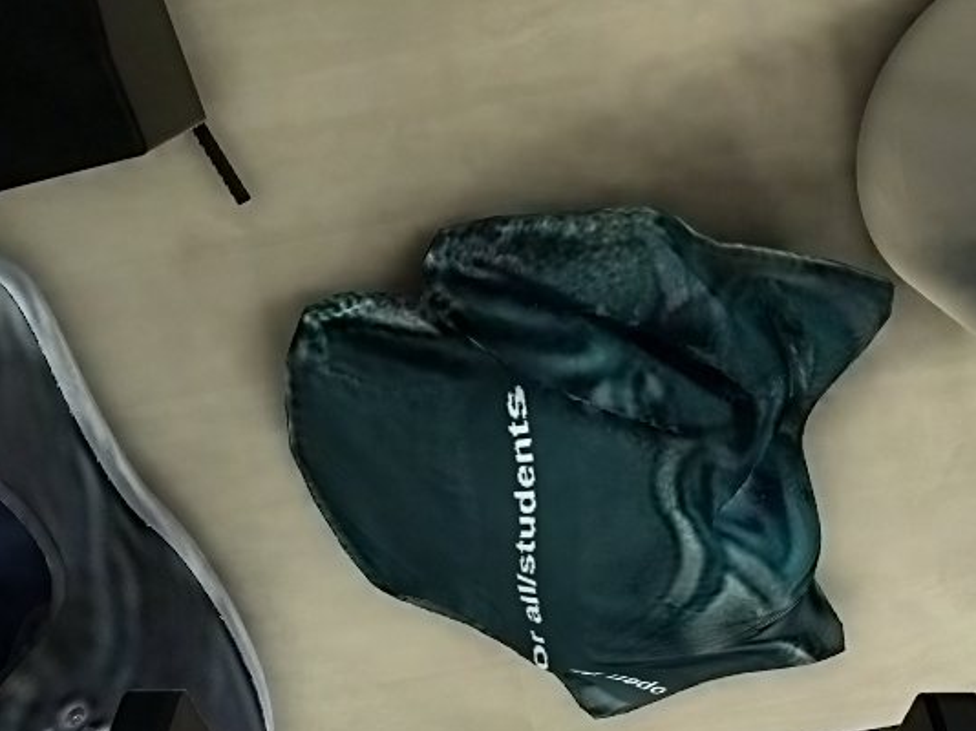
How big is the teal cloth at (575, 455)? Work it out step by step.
True size: about 16.1 cm
Opposite edges: (287, 416), (813, 488)
Size in pixels = sqrt((813 - 287)^2 + (488 - 416)^2) = 531 px
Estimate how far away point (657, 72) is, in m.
0.25
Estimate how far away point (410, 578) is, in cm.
30.2
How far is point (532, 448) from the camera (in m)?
0.23
